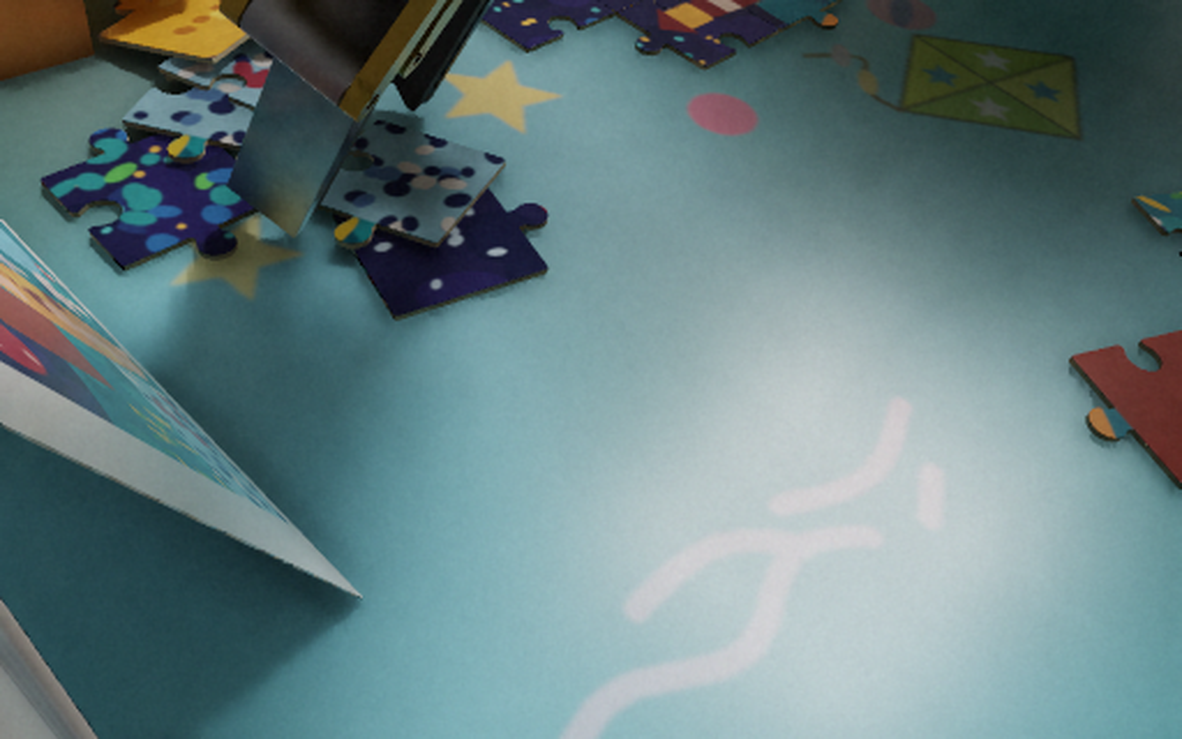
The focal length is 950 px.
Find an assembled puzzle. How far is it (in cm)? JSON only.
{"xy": [698, 38], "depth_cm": 35.4}
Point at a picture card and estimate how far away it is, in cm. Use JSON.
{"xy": [56, 361], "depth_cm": 15.0}
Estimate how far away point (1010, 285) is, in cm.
28.7
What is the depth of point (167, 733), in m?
0.173
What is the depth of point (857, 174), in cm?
31.5
